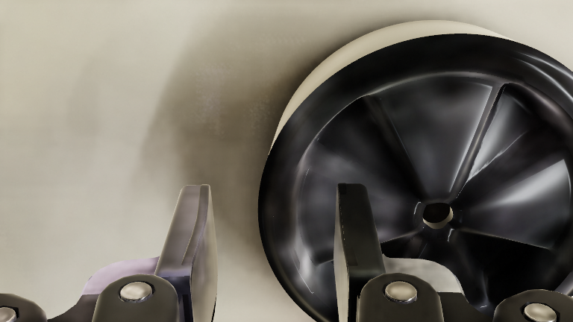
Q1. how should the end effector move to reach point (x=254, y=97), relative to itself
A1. The displacement from the fingertips to point (x=254, y=97) in the end-effector frame is 0.6 cm to the left, 1.8 cm up and 3.5 cm forward.

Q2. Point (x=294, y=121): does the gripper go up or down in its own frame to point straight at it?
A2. To aim directly at point (x=294, y=121), the end effector must shift, in its own frame, up.

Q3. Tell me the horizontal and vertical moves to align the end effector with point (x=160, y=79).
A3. You point straight at point (x=160, y=79) after moving 3.0 cm to the left and 2.3 cm up.

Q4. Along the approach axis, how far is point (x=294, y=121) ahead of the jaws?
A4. Along the gripper's pointing direction, point (x=294, y=121) lies ahead of the fingertips by 0.7 cm.

